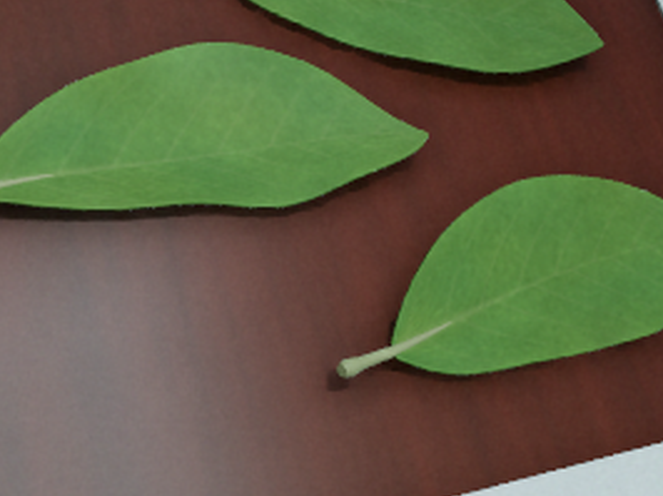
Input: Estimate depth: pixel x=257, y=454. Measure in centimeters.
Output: 18.6 centimetres
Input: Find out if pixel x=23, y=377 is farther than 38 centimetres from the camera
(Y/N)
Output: N
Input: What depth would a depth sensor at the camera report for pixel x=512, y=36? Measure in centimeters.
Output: 24.8 centimetres
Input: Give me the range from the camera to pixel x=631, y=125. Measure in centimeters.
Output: 25.5 centimetres
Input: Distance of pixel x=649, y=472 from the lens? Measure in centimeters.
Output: 21.2 centimetres
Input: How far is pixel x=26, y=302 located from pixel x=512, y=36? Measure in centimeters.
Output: 13.8 centimetres
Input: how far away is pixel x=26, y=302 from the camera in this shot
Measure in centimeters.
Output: 18.2 centimetres
